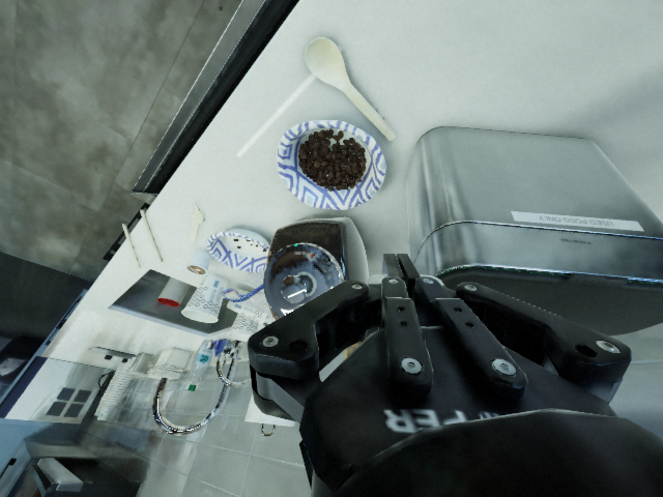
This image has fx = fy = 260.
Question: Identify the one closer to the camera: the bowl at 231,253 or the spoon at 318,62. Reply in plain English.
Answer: Between the bowl at 231,253 and the spoon at 318,62, the lens is nearest to the spoon.

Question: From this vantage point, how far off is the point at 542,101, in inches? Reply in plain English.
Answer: The estimated depth of the point at 542,101 from the camera is 11.2 inches.

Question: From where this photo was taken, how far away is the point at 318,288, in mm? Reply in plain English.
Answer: From the viewpoint of this photo, the point at 318,288 is 389 millimeters away.

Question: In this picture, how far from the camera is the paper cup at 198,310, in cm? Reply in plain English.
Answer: In this image, the depth of the paper cup at 198,310 is roughly 67.4 centimeters.

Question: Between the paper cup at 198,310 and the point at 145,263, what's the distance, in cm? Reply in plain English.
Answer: The segment joining the paper cup at 198,310 and the point at 145,263 has a length of 22.4 centimeters.

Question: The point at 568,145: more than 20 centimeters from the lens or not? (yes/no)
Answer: yes

